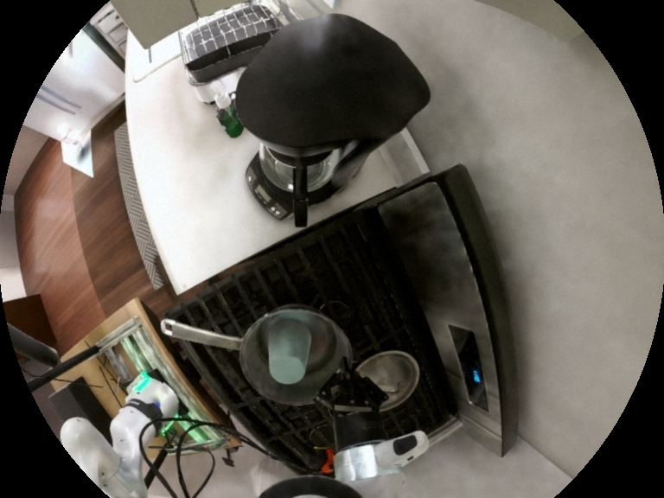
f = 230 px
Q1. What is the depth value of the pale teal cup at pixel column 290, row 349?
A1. Estimated at 0.331 m.

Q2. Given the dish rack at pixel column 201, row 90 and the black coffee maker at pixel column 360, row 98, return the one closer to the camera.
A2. The black coffee maker is closer.

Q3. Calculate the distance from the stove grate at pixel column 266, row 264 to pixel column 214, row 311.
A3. Roughly 0.184 m in a straight line.

